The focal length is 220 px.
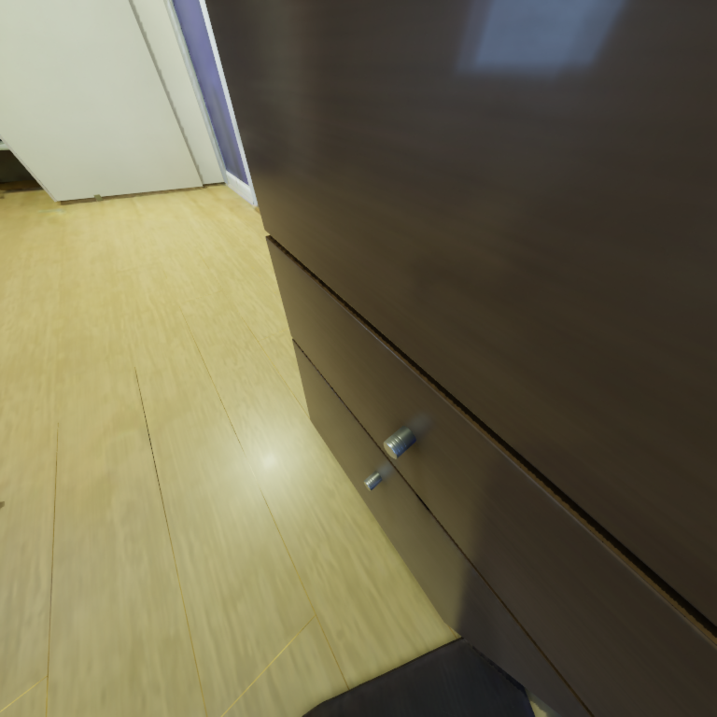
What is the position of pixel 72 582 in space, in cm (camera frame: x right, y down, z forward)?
(-40.5, 31.7, 30.7)

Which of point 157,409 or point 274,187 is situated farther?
point 157,409

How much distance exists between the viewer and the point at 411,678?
0.267 metres

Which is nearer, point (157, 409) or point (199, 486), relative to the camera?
point (199, 486)

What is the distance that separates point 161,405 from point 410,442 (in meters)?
0.586

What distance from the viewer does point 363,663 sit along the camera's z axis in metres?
0.277

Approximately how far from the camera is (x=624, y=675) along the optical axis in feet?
0.262

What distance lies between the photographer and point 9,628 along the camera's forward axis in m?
0.278

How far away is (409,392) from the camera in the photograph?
0.354ft

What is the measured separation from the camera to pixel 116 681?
0.849 ft

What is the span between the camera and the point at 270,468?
0.411m

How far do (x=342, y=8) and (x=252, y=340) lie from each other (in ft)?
2.074

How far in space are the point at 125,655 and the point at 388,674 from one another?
1.080 feet

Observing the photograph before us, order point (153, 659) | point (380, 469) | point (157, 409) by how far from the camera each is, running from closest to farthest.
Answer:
point (380, 469) → point (153, 659) → point (157, 409)

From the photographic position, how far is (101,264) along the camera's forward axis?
0.805 m

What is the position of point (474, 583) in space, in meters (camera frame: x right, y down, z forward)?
(0.082, 0.158, 0.153)

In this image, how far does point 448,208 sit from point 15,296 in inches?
49.64
